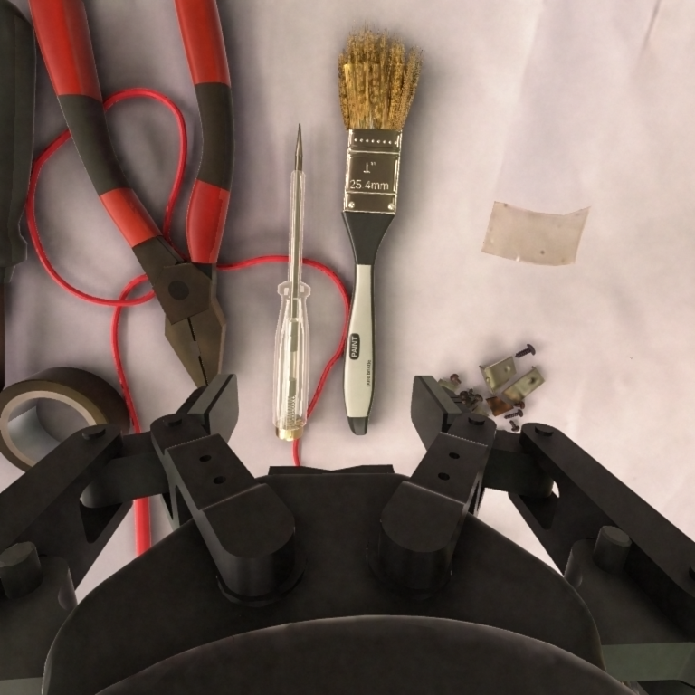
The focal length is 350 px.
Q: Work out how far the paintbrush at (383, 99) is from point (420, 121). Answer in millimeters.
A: The distance is about 24 millimeters.
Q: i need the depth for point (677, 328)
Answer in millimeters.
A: It's about 216 millimeters away.
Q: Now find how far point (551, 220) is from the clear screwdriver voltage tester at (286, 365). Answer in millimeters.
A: Just about 163 millimeters.
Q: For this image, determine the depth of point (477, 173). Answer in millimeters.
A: About 182 millimeters from the camera.
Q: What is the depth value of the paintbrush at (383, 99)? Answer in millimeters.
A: Its depth is about 159 millimeters.
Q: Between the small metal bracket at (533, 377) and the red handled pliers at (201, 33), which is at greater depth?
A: Looks like the small metal bracket.
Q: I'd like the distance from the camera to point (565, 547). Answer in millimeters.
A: Maybe 86 millimeters.
